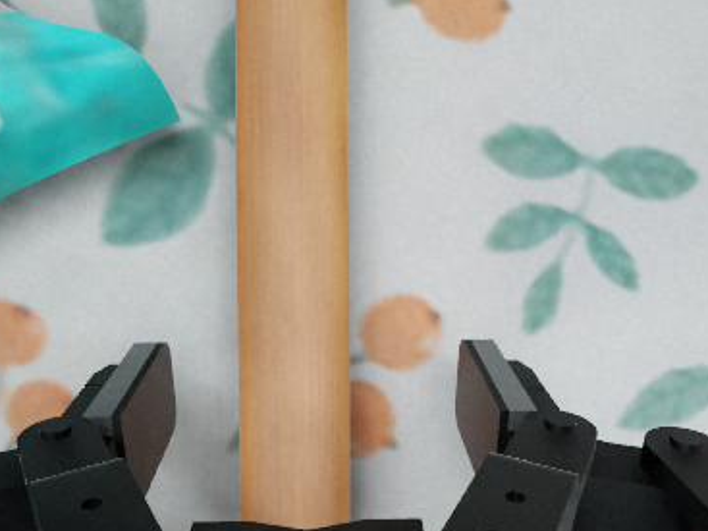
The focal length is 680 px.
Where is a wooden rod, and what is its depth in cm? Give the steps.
Position in the image: (307, 70)
Opposite edges: (235, 183), (349, 183)
Span in the image = 349 - 235 = 114 px
Physical span ≈ 2.7 cm
Depth = focal length * physical span / span in the image = 680 * 2.7 / 114 = 16.1 cm
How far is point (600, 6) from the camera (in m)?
0.179
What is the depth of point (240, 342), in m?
0.162
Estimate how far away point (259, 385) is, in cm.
15.6
